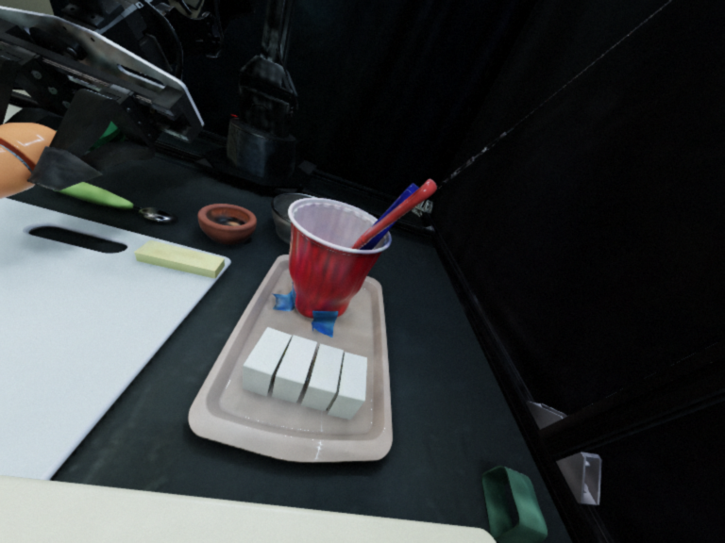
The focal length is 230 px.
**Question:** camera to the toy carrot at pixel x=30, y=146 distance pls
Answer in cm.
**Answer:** 16.3

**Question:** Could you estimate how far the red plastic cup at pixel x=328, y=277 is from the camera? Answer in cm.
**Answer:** 20.4

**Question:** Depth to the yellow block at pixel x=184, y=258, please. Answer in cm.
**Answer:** 24.7

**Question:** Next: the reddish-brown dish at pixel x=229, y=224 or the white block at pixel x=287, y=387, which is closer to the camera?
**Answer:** white block

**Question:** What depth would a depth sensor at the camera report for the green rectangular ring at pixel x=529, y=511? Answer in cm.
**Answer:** 15.7

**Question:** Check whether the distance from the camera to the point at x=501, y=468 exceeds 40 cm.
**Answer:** No

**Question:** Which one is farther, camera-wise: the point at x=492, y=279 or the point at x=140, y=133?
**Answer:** point at x=492, y=279

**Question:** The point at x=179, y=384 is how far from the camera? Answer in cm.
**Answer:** 17.5

